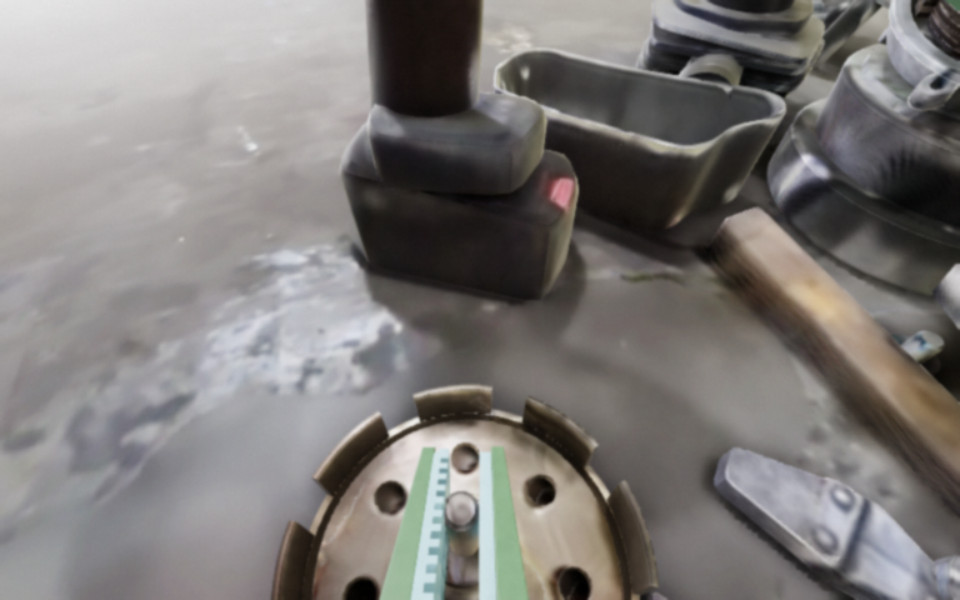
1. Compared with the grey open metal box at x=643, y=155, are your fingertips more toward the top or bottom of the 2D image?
The fingertips are closer to the bottom edge than the grey open metal box at x=643, y=155.
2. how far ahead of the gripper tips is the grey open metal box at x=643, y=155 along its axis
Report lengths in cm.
Still 17.7 cm.
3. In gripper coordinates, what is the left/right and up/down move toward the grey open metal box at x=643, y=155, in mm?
Shift 102 mm right and 90 mm up.
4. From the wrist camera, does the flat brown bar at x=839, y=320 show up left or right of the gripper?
Should be right.
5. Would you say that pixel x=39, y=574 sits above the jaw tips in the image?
No.
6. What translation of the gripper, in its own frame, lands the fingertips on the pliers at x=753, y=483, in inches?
It's 4.7 in right, 1.7 in down and 2.1 in forward.
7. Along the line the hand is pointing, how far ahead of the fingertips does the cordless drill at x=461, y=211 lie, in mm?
Close to 127 mm.
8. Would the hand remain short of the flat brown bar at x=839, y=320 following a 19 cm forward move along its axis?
no
